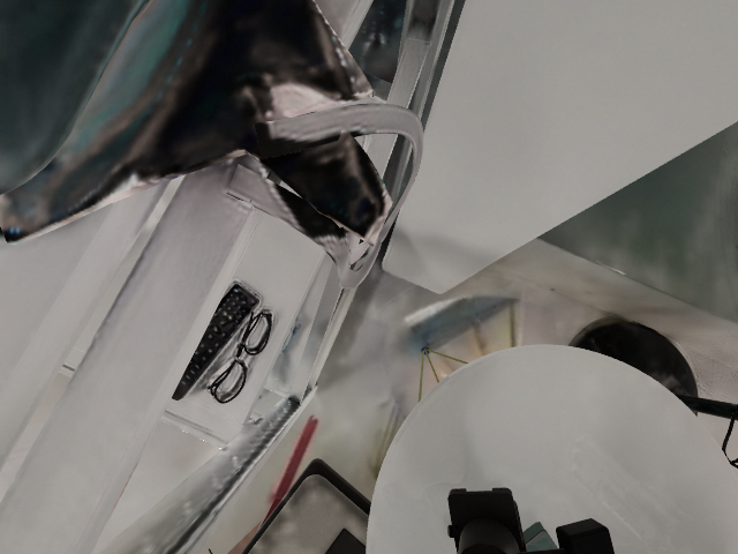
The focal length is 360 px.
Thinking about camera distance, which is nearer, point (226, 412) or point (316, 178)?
point (316, 178)

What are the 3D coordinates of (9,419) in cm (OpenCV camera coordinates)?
(-13.2, 5.2, 13.1)

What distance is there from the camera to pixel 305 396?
88.6 centimetres

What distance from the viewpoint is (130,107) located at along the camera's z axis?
0.13 m

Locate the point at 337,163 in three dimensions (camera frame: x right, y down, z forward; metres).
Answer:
(-0.013, -0.048, 0.149)

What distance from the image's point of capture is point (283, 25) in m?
0.14

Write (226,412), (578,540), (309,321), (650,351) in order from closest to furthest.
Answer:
(578,540) → (226,412) → (309,321) → (650,351)

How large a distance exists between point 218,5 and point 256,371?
0.46m

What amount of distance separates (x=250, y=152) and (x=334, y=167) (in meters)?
0.03

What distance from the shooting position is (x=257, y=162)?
0.14m

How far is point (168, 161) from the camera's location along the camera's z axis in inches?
5.28

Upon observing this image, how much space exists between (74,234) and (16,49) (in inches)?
2.70

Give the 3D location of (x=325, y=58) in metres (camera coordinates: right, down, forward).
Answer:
(-0.018, -0.090, 0.146)

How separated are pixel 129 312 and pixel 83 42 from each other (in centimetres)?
8.6

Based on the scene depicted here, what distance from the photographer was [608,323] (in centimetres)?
115.4

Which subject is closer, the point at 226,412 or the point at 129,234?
the point at 129,234

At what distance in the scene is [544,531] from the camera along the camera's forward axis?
0.43 m

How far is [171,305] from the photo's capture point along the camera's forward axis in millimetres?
133

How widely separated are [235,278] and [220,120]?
17.02 inches

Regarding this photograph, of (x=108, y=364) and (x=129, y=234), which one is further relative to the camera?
(x=129, y=234)

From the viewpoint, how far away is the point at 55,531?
0.12 metres

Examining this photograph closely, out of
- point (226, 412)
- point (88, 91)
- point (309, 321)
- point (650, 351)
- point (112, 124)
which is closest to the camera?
point (88, 91)

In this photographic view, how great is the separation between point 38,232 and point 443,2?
1.427ft
